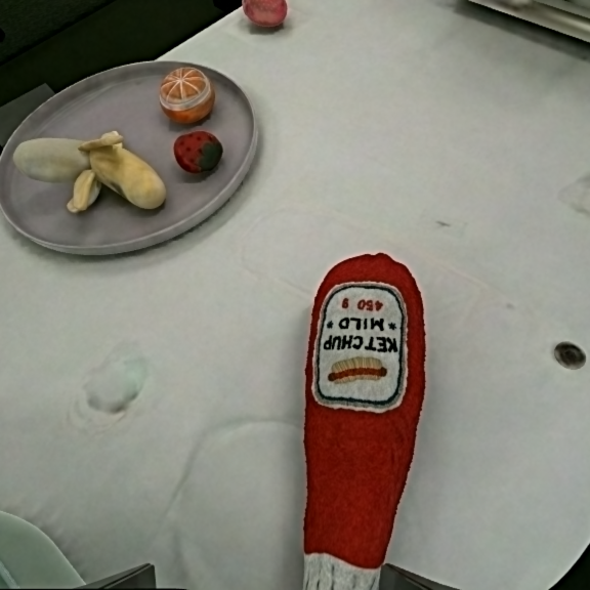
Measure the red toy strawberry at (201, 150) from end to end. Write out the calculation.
True size ≈ 4.5 cm
Endpoints: (176, 159), (221, 144)
Size in pixels = √((221 - 176)² + (159 - 144)²) = 47 px
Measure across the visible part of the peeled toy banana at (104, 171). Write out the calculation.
True size ≈ 10.7 cm
Endpoints: (26, 177), (152, 168)
Size in pixels = √((152 - 26)² + (177 - 168)²) = 126 px
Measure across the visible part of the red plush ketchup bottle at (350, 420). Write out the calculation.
True size ≈ 6.5 cm
Endpoints: (305, 420), (418, 422)
Size in pixels = √((418 - 305)² + (422 - 420)²) = 113 px
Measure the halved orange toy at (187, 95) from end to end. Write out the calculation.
True size ≈ 5.6 cm
Endpoints: (187, 67), (187, 122)
Size in pixels = 122 - 67 = 55 px
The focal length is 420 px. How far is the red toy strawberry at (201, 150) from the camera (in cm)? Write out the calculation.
Depth = focal length × true size / size in pixels = 420 × 4.5 / 47 = 40.2 cm
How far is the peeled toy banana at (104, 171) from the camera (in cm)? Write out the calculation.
Depth = focal length × true size / size in pixels = 420 × 10.7 / 126 = 35.7 cm
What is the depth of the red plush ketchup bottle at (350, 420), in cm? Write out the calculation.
Depth = focal length × true size / size in pixels = 420 × 6.5 / 113 = 24.2 cm
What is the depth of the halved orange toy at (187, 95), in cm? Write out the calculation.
Depth = focal length × true size / size in pixels = 420 × 5.6 / 55 = 42.8 cm
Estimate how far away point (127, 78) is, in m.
0.509
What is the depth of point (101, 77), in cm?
50.1
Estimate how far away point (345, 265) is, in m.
0.272
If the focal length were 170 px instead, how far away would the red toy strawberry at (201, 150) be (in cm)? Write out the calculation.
Depth = focal length × true size / size in pixels = 170 × 4.5 / 47 = 16.3 cm
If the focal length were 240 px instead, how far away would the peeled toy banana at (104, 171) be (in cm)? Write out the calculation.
Depth = focal length × true size / size in pixels = 240 × 10.7 / 126 = 20.4 cm
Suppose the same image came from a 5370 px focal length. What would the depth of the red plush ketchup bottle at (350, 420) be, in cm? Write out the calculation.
Depth = focal length × true size / size in pixels = 5370 × 6.5 / 113 = 308.9 cm
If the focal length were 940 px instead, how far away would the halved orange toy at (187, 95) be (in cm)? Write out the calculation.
Depth = focal length × true size / size in pixels = 940 × 5.6 / 55 = 95.7 cm
